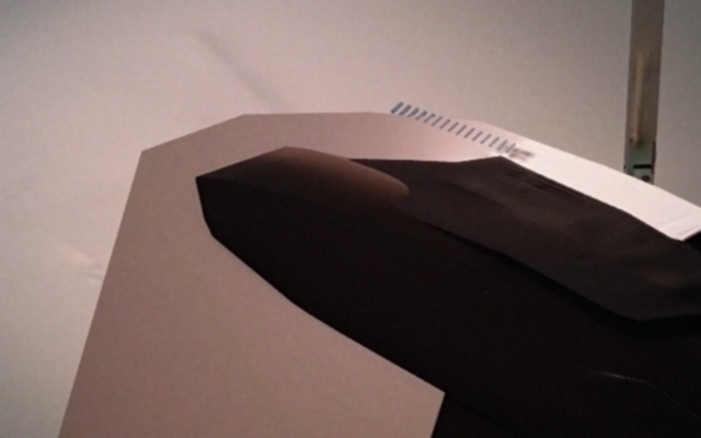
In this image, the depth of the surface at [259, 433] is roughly 1.60 meters.
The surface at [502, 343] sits 1.62 meters from the camera.
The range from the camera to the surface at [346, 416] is 1.61 meters.
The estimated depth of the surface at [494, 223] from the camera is 1.71 meters.
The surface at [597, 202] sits 1.72 meters from the camera.
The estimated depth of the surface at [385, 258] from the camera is 1.69 meters.
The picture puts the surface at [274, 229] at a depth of 1.74 meters.
